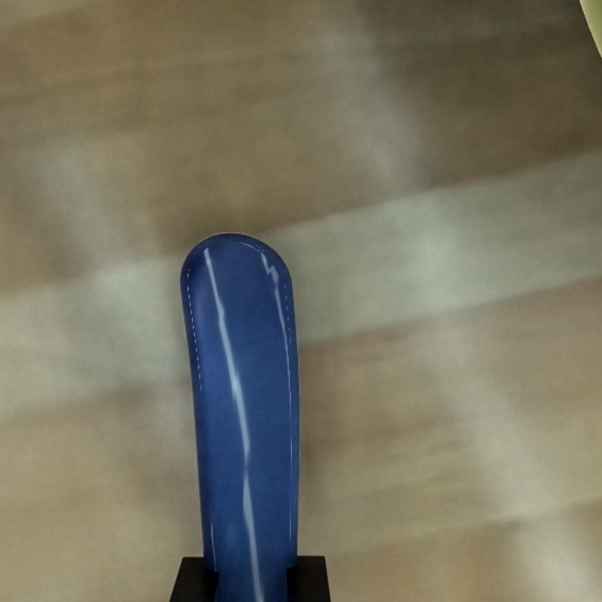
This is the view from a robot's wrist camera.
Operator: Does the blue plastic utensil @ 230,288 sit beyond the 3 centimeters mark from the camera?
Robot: Yep.
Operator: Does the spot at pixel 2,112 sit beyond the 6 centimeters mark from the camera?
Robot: Yep.
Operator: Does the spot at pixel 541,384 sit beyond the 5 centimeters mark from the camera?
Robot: Yep.
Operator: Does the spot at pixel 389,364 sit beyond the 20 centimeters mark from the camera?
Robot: Nope.
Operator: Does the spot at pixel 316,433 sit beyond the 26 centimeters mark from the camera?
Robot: Nope.
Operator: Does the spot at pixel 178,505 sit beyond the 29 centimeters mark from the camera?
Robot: Nope.
